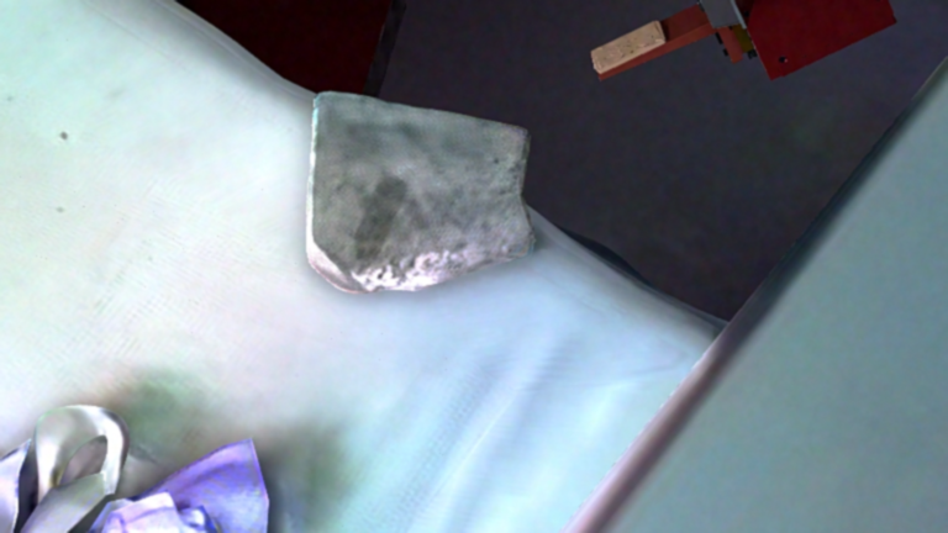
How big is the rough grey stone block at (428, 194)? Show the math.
True size ≈ 11.8 cm
Edges: (307, 191), (524, 197)
Size in pixels = sqrt((524 - 307)^2 + (197 - 191)^2) = 217 px
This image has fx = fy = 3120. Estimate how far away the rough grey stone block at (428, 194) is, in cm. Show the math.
Distance from the camera = focal length * true size / size in pixels = 3120 * 11.8 / 217 = 169.7 cm
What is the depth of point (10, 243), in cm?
170.5
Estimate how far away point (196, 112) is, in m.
1.745
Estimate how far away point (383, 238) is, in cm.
168.3
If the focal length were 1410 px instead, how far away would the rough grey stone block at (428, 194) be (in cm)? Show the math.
Distance from the camera = focal length * true size / size in pixels = 1410 * 11.8 / 217 = 76.7 cm
